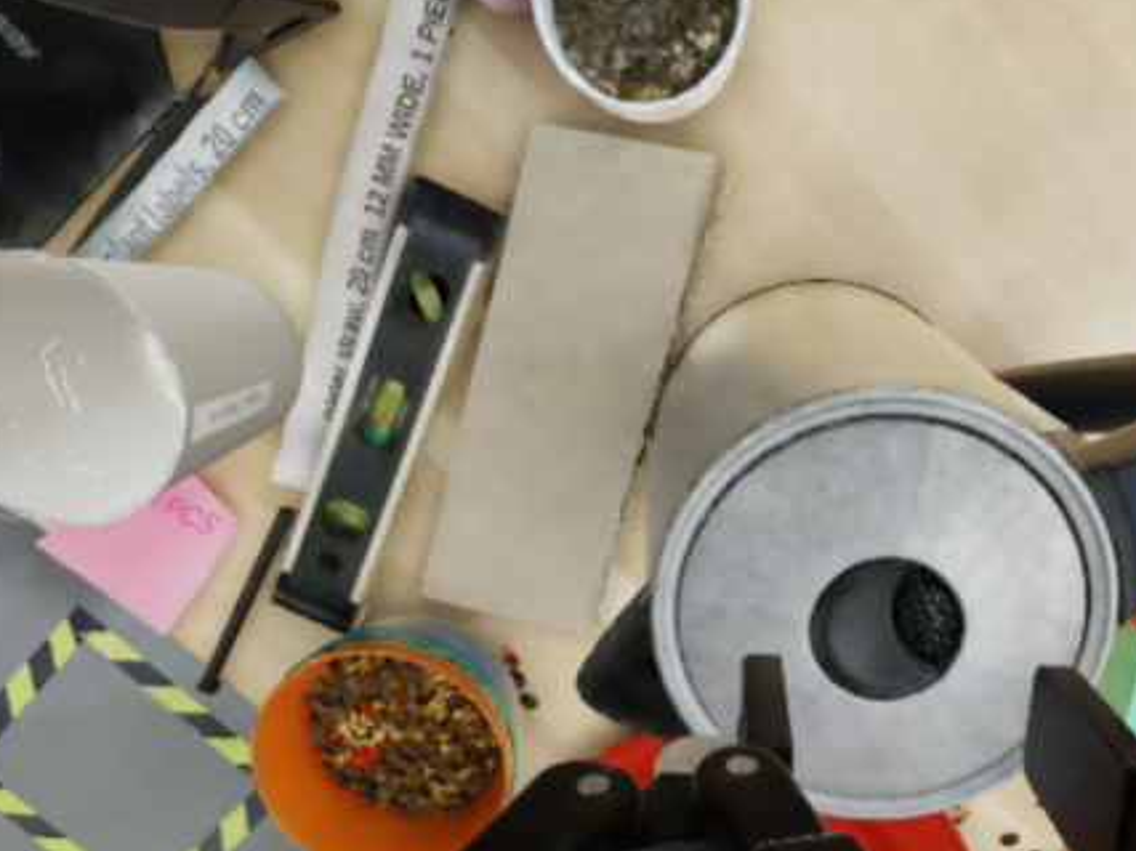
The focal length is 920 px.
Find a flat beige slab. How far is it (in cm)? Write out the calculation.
Pixel: (557, 538)
Edges: (518, 619), (634, 141)
Size in pixels = √((634 - 518)² + (619 - 141)²) = 492 px
Actual size ≈ 22.8 cm
Depth = focal length × actual size / size in pixels = 920 × 22.8 / 492 = 42.6 cm
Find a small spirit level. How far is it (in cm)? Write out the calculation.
Pixel: (432, 312)
Edges: (312, 622), (464, 194)
Size in pixels = √((464 - 312)² + (622 - 194)²) = 454 px
Actual size ≈ 21.9 cm
Depth = focal length × actual size / size in pixels = 920 × 21.9 / 454 = 44.4 cm
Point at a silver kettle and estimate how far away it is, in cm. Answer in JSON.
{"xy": [855, 501], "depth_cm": 21.8}
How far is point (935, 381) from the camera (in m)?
0.223
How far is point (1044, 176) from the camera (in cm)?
40.1
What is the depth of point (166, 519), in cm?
44.7
